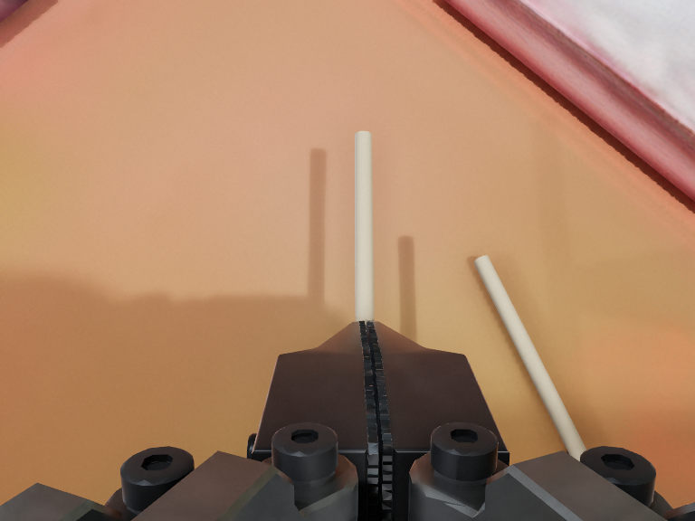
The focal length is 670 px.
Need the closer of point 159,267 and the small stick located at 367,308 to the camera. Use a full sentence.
Of point 159,267 and the small stick located at 367,308, the lower depth value goes to the small stick located at 367,308.
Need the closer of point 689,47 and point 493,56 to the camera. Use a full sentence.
Of point 689,47 and point 493,56, the lower depth value goes to point 689,47.
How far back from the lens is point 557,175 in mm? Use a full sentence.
From where the picture was taken, point 557,175 is about 165 mm away.
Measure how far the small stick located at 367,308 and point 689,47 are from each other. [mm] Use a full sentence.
Going straight from the small stick located at 367,308 to point 689,47 covers 90 mm.
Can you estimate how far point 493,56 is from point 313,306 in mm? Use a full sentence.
The actual distance between point 313,306 and point 493,56 is close to 82 mm.
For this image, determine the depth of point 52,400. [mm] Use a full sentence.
By my estimate, point 52,400 is 170 mm from the camera.
